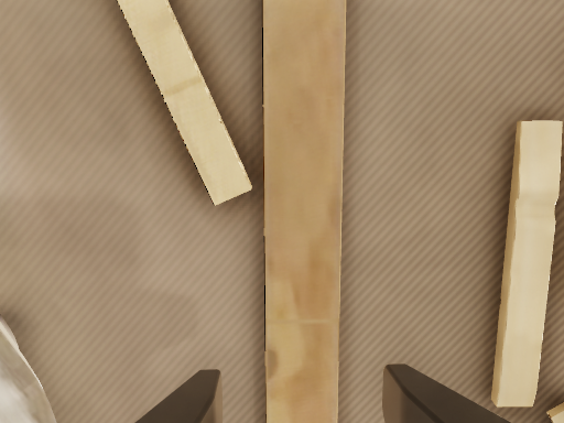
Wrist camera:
How far ahead of the fingertips, along the gripper's axis, is the wooden stick near x=169, y=66? No need to be exact. Spell it out.
three centimetres
How far are you from the wooden slat near x=306, y=336? Measure from the fingertips. No need to be exact. Spell it out.
three centimetres
How far in front of the end effector tip, along its axis, is the short wooden stick near x=527, y=193? No need to be exact. Spell it out.
three centimetres
Which ways, and how much each, should the gripper shift so its fingertips land on pixel x=552, y=191? No need to be exact. Spell it out.
right by six centimetres, then up by three centimetres, then forward by three centimetres
